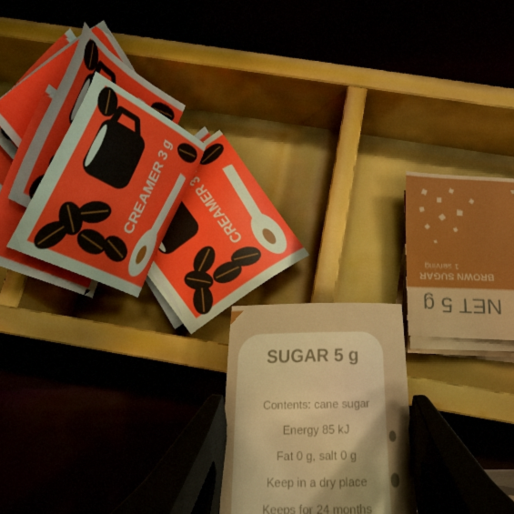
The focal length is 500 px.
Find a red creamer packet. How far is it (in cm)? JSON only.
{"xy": [95, 226], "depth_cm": 16.4}
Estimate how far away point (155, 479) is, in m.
0.09
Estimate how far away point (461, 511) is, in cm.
8.6
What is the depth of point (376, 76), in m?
0.19
